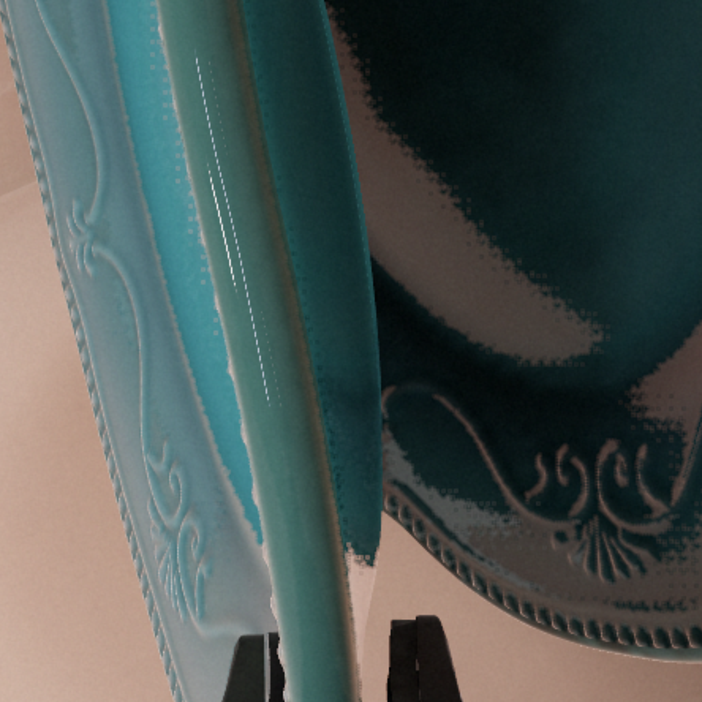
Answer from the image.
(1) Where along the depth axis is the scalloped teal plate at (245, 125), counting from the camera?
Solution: about 8.8cm
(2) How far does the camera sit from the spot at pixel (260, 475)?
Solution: about 9.2cm
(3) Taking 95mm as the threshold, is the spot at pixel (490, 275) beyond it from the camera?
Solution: yes
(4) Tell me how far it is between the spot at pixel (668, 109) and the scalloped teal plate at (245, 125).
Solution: about 10.8cm
